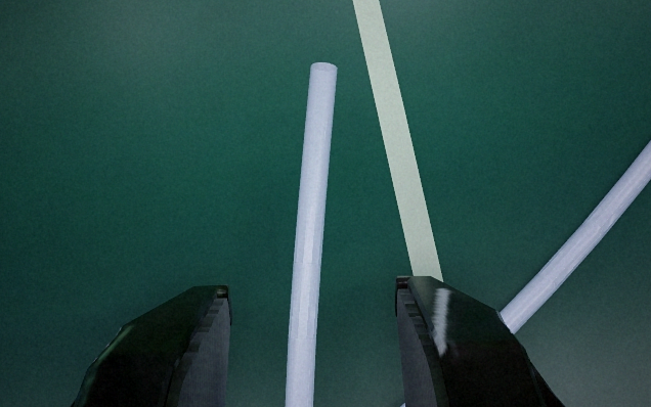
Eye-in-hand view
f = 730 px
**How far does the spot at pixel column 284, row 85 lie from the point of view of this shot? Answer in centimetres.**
13.0 centimetres

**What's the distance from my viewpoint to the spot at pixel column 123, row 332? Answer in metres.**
0.073 metres

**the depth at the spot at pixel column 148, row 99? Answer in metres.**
0.131 metres

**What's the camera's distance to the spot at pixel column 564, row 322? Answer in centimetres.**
11.7 centimetres

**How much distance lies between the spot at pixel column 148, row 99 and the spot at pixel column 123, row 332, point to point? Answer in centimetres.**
6.7 centimetres

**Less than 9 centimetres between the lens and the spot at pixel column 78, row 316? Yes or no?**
no

